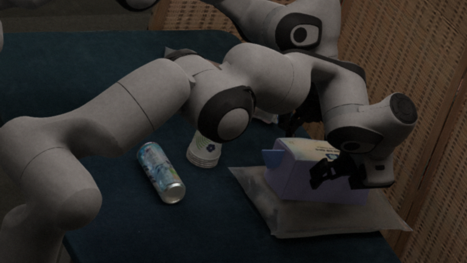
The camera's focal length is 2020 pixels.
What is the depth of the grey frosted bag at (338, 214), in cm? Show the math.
Real size ≈ 36.3 cm
Opposite edges: (248, 197), (412, 229)
Size in the image = √((412 − 248)² + (229 − 197)²) = 167 px
Depth = focal length × real size ÷ size in the image = 2020 × 36.3 ÷ 167 = 439.1 cm
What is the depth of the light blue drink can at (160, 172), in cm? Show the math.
Real size ≈ 5.4 cm
Opposite edges: (150, 179), (172, 166)
Size in the image = √((172 − 150)² + (179 − 166)²) = 26 px
Depth = focal length × real size ÷ size in the image = 2020 × 5.4 ÷ 26 = 419.5 cm
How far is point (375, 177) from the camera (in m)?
4.029
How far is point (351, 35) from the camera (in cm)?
495.8
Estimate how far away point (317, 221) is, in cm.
420.8
